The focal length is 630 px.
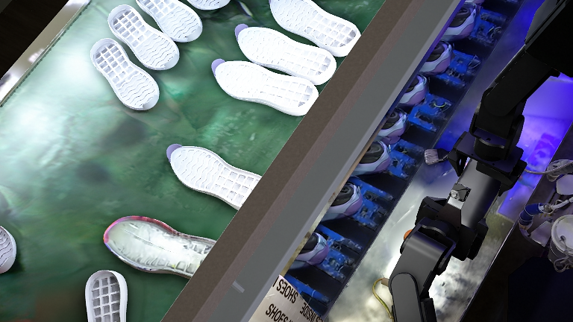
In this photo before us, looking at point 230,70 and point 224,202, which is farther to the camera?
point 230,70

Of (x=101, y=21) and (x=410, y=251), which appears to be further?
(x=101, y=21)

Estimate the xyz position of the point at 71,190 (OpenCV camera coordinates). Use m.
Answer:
(-0.423, 0.058, 1.241)

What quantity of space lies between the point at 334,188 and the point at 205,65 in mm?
624

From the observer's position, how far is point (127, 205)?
1.20 metres

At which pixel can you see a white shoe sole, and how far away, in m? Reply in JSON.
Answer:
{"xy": [283, 92], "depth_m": 1.212}

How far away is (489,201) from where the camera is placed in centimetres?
118.3

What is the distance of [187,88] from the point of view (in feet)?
4.21

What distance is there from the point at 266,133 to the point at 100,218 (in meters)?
0.35

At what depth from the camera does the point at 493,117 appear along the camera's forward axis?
40.77 inches

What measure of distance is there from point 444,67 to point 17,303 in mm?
1092

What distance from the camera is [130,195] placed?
3.947 feet

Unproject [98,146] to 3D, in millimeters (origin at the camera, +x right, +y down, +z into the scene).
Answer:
(-378, -29, 1272)

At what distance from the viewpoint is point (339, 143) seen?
773mm

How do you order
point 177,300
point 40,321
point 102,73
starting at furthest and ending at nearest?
point 102,73
point 40,321
point 177,300

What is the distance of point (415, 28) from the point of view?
0.82 m

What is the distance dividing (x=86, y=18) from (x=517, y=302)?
4.375 ft

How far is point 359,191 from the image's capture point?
1428mm
